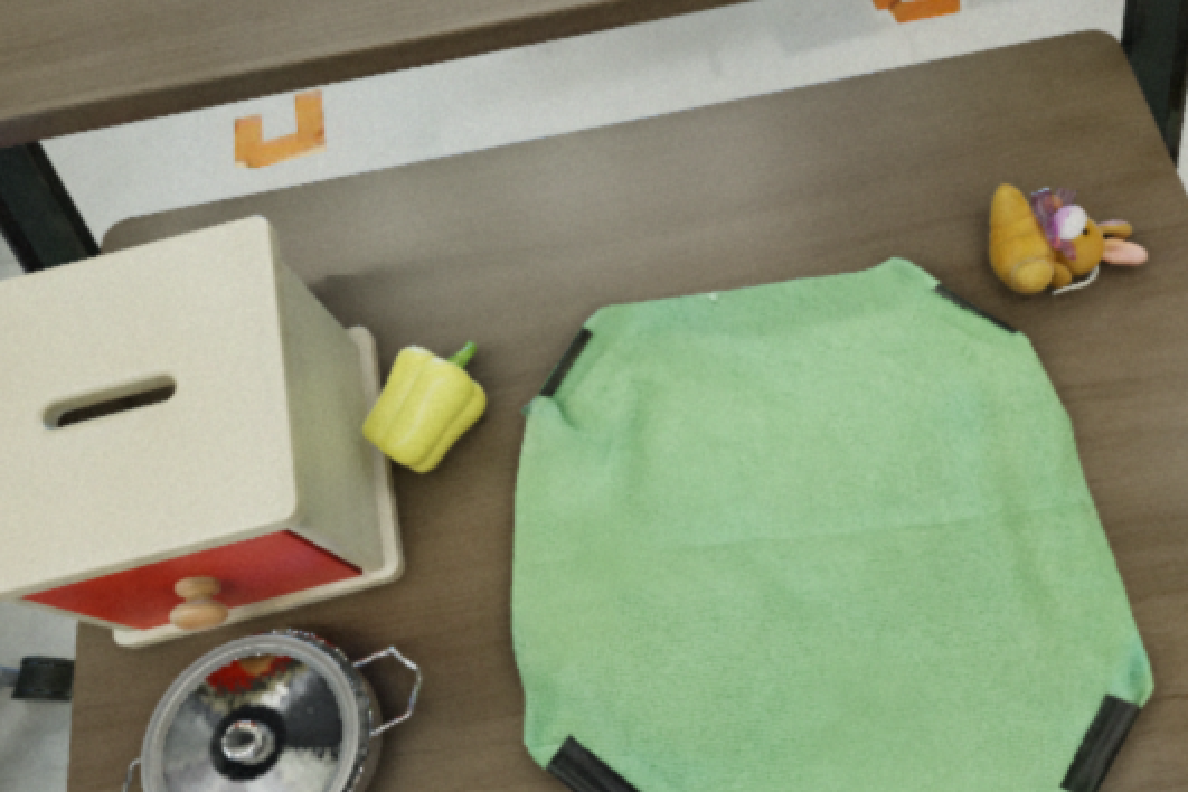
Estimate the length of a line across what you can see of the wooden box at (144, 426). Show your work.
Physical size ≈ 17.4 cm
Endpoints: (101, 255), (196, 632)
Size in the image = √((196 − 101)² + (632 − 255)²) = 389 px
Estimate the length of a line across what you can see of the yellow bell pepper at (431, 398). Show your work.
Physical size ≈ 6.5 cm
Endpoints: (401, 462), (454, 353)
Size in the image = √((454 − 401)² + (462 − 353)²) = 121 px
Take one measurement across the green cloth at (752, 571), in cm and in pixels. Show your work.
Physical size ≈ 29.2 cm
Endpoints: (512, 600), (1102, 530)
Size in the image = √((1102 − 512)² + (600 − 530)²) = 594 px
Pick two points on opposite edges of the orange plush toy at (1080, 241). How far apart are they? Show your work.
Physical size ≈ 8.0 cm
Endpoints: (989, 236), (1136, 245)
Size in the image = √((1136 − 989)² + (245 − 236)²) = 147 px
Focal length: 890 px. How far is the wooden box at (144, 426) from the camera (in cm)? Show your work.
Depth = focal length × physical size ÷ size in the image = 890 × 17.4 ÷ 389 = 39.8 cm
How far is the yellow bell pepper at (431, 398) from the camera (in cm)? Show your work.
Depth = focal length × physical size ÷ size in the image = 890 × 6.5 ÷ 121 = 47.8 cm
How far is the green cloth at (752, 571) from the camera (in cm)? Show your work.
Depth = focal length × physical size ÷ size in the image = 890 × 29.2 ÷ 594 = 43.8 cm
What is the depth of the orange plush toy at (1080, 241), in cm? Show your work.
Depth = focal length × physical size ÷ size in the image = 890 × 8.0 ÷ 147 = 48.4 cm
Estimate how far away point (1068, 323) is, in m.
0.476
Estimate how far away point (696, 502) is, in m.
0.455
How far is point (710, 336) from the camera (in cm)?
48.7
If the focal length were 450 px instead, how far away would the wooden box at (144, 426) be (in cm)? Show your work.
Depth = focal length × physical size ÷ size in the image = 450 × 17.4 ÷ 389 = 20.1 cm
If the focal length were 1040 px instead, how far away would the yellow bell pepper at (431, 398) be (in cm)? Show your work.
Depth = focal length × physical size ÷ size in the image = 1040 × 6.5 ÷ 121 = 55.9 cm
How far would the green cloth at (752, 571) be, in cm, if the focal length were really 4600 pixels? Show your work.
Depth = focal length × physical size ÷ size in the image = 4600 × 29.2 ÷ 594 = 226.1 cm
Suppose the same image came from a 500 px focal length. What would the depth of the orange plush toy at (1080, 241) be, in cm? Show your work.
Depth = focal length × physical size ÷ size in the image = 500 × 8.0 ÷ 147 = 27.2 cm
